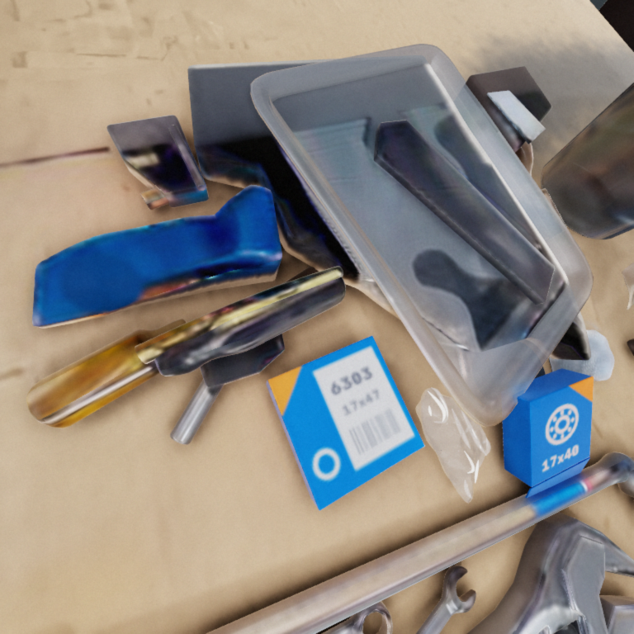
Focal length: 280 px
From the viewpoint of this photo, the dark box seen at (514, 111) is 169 millimeters away.
Relative to the camera, the long handled ratchet seen at (386, 579) sits at a depth of 100 millimeters.
The estimated depth of the small dark block seen at (147, 159) from the camera is 131 millimeters.
The clear plastic tray seen at (470, 380) sits 127 millimeters from the camera.
The depth of the blue bearing box seen at (343, 422) is 109 millimeters.
The distance of the blue bearing box seen at (343, 422) from the dark box seen at (514, 111) is about 205 millimeters.
